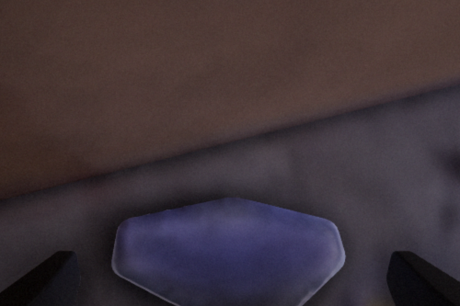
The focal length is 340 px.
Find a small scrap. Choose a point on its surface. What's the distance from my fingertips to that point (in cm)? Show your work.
Where the fingertips would meet: at (233, 267), depth ≈ 8.8 cm
Small scrap: at (263, 258), depth ≈ 9.7 cm
Forward = object depth - fingertip depth = 9.7 - 8.8 = 0.9 cm
Right of the fingertips ≈ 0.9 cm
Down from the fingertips ≈ 0.1 cm
Total distance = √(forward² + right² + down²) = √(0.9² + 0.9² + 0.1²) = 1.3 cm
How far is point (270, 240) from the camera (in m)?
0.098
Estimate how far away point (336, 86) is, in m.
0.097
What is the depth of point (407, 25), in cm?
7.5
